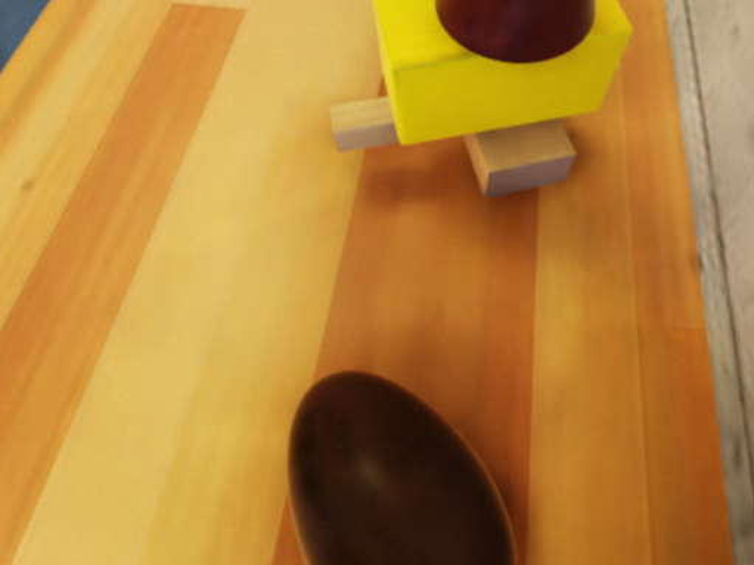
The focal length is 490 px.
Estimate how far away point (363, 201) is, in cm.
16.0
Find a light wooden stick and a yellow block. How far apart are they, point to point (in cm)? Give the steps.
Light wooden stick: at (372, 120), depth ≈ 14.2 cm
Yellow block: at (446, 101), depth ≈ 12.5 cm
Difference across the image ≈ 2.1 cm
Depth difference = 14.2 - 12.5 = 1.7 cm
Distance = sqrt(difference across the image^2 + depth difference^2) = sqrt(2.1^2 + 1.7^2) = 2.7 cm
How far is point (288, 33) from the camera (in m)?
0.193
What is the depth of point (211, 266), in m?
0.149
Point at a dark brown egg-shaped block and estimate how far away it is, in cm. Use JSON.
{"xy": [393, 480], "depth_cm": 8.9}
